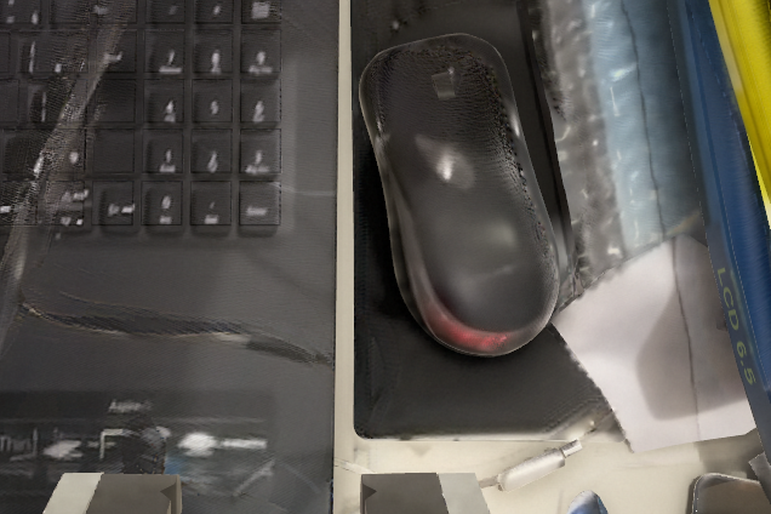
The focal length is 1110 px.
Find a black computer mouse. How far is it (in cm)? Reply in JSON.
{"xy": [458, 156], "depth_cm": 36.9}
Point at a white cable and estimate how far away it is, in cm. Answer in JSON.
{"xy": [540, 462], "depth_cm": 37.7}
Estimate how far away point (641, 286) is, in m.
0.374
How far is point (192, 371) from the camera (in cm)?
37.4
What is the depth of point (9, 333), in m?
0.377
